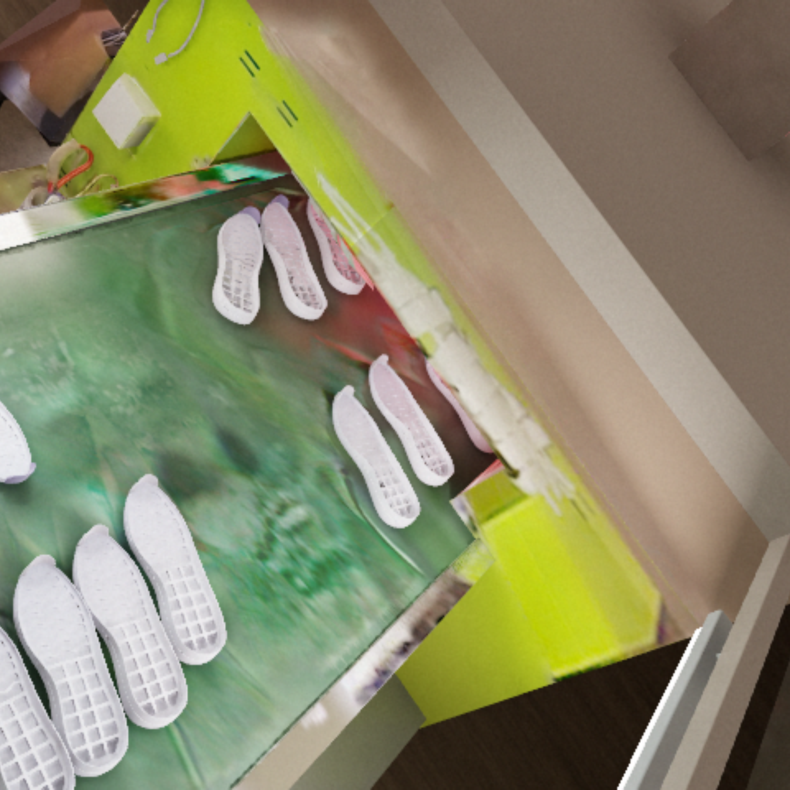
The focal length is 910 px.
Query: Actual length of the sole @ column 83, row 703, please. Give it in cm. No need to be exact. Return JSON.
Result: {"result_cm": 23}
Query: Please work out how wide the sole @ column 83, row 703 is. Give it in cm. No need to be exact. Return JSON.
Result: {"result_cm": 7}
